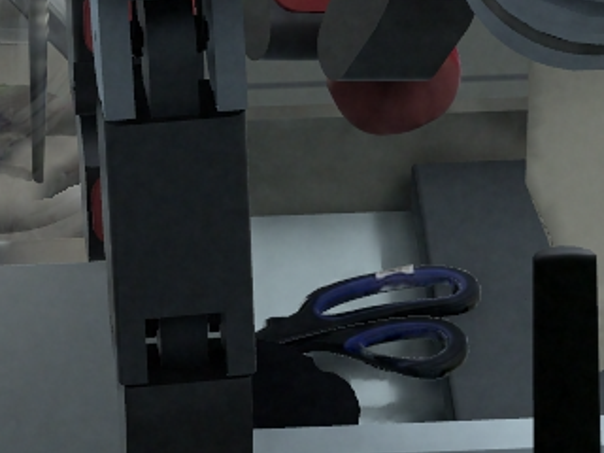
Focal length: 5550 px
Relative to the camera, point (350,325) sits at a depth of 7 feet.
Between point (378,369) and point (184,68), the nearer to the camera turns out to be point (184,68).
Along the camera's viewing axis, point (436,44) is 7 feet out.
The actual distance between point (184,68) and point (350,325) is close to 2 feet.
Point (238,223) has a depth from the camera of 5 feet.
